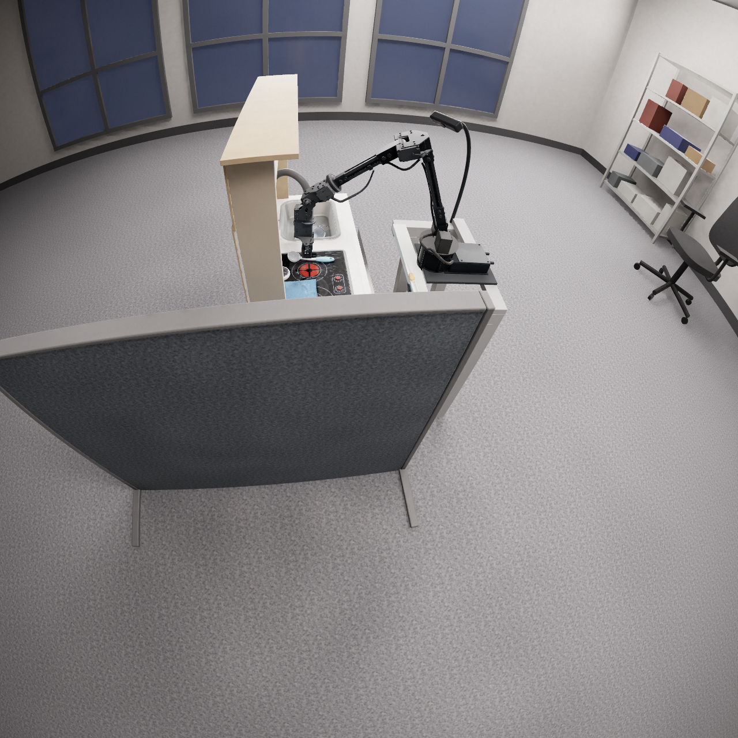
Operator: From where the camera stands, is the point at <210, 691> or the point at <617, 532> closer?
Robot: point at <210, 691>
Operator: At what distance from the camera does the point at <378, 448> appear in centimeters?
Robot: 105.9
Operator: the point at <204, 506> further from lens than the point at <294, 258>
Answer yes or no.
Robot: Yes.
Operator: How far is the point at <378, 448> to the point at <204, 506> in centimeters?
Robot: 67.5
Operator: What's the camera depth reading for the point at <556, 730> in centimeters?
Robot: 73.6
Operator: Please tell me the depth of the point at <294, 250> as seen from the camera. (Unit: centimeters)
Robot: 96.8
